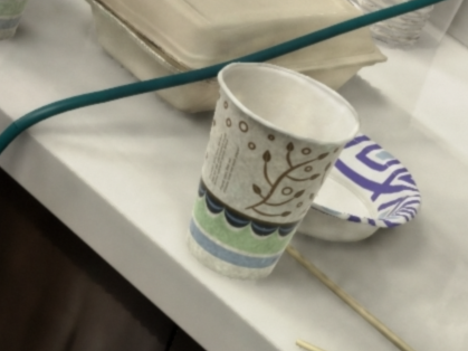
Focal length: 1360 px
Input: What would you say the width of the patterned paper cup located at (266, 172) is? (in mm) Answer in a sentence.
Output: The breadth of the patterned paper cup located at (266, 172) is about 74 millimetres.
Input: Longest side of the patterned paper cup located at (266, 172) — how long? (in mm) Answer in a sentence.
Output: Based on the photo, the length of the patterned paper cup located at (266, 172) is estimated at 134 millimetres.
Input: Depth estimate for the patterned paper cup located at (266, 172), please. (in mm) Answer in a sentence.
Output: From where the picture was taken, the patterned paper cup located at (266, 172) is about 805 millimetres away.
